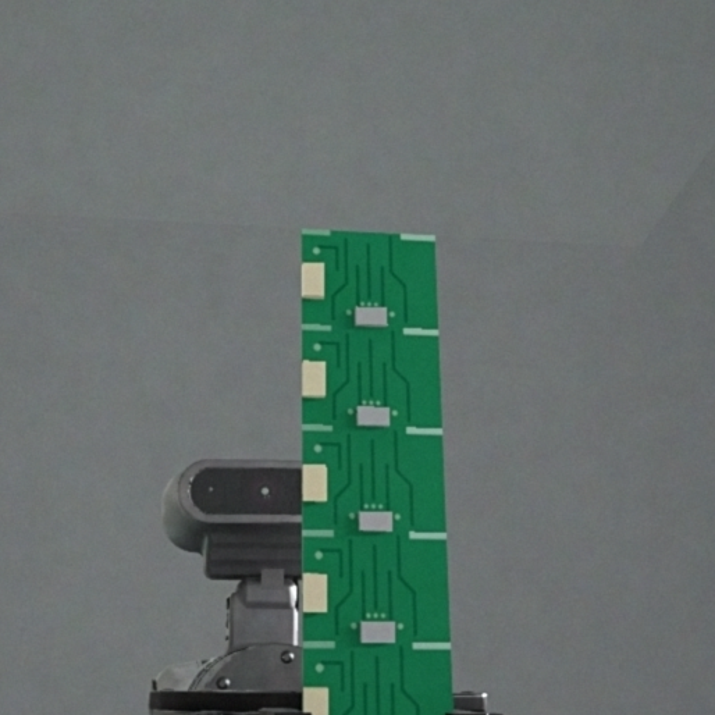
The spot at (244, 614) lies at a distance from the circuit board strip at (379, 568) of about 196 mm.
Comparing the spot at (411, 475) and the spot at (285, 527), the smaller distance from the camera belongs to the spot at (411, 475).
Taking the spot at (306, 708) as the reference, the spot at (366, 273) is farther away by 35 mm.
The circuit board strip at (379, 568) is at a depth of 208 mm.
